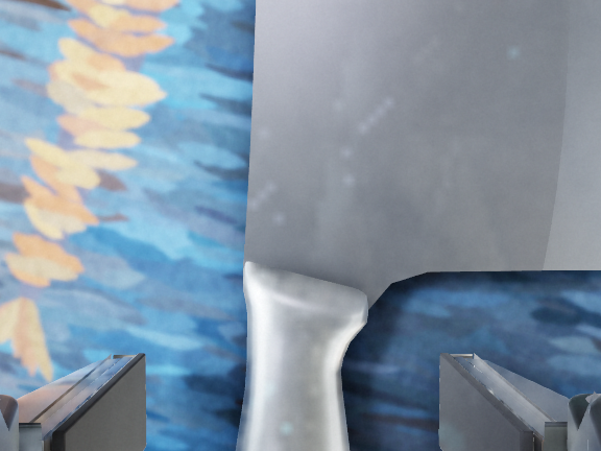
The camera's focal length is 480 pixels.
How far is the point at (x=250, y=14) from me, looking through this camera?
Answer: 4 in
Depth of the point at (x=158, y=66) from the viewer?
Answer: 4 in
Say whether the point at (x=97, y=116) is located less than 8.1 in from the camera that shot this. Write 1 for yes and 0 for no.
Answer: 1
